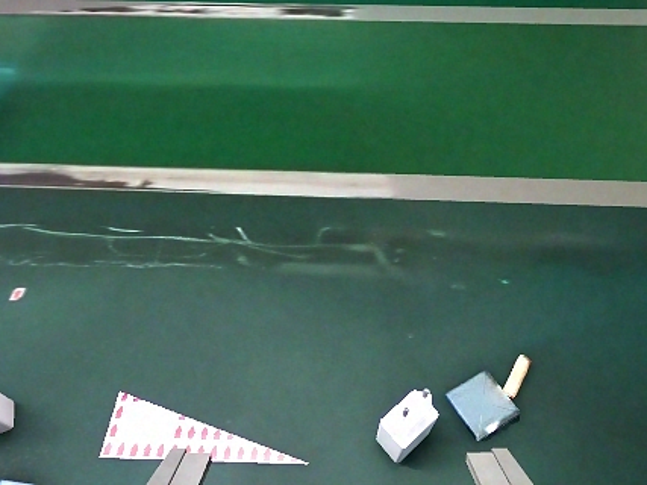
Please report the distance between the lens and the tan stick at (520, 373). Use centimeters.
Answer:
37.8cm
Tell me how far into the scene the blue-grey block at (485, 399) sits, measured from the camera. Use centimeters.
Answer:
36.3cm
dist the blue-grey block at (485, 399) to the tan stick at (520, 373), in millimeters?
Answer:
42mm
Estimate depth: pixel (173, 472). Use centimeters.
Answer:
12.3cm
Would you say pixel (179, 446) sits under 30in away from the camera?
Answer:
yes
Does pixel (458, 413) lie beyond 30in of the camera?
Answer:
no
